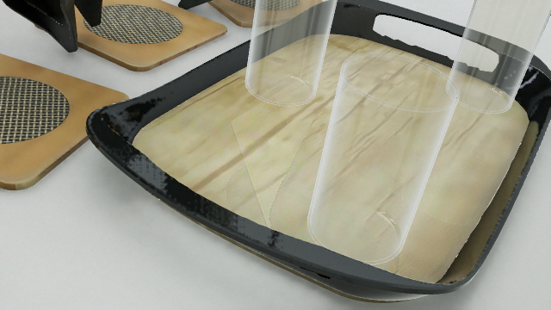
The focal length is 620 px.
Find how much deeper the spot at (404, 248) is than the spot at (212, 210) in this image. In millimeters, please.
around 57 millimeters

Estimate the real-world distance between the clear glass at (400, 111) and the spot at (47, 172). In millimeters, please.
around 247 millimeters

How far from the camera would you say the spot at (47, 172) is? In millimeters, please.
around 429 millimeters

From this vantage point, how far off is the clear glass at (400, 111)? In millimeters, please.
around 329 millimeters

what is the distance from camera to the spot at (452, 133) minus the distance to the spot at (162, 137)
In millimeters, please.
around 78 millimeters

